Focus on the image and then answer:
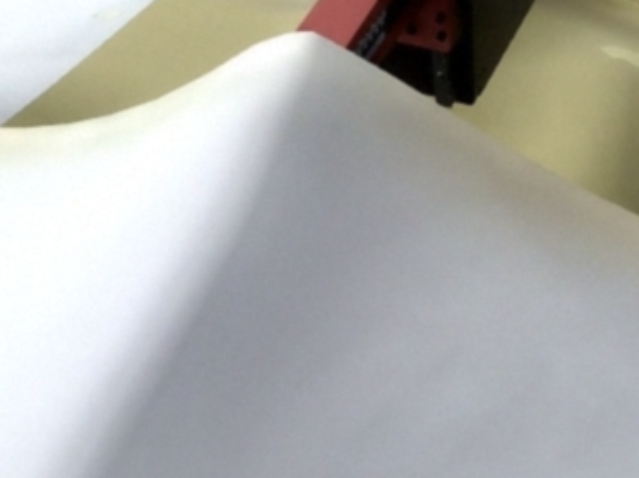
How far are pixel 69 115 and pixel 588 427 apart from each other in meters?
0.42

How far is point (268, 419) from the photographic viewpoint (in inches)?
7.26

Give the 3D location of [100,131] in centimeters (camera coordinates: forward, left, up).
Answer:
(30.0, 7.8, 3.8)

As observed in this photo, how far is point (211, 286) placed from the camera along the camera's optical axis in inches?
7.76

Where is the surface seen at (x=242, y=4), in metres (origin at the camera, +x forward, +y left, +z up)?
(0.659, 0.061, 0.187)

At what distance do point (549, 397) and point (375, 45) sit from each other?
13.1 centimetres

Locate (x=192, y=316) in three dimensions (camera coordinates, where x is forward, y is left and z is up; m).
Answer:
(0.192, 0.029, -0.018)

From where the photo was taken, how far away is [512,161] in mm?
247

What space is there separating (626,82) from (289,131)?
32.0 centimetres

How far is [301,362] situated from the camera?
19.4 cm

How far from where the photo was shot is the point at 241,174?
217 mm

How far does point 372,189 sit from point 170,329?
0.07 metres

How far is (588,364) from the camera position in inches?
7.70

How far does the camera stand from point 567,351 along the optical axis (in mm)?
200

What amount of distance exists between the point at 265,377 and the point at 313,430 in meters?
0.02

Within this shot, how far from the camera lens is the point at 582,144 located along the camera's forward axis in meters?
0.43

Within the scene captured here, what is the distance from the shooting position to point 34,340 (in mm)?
201
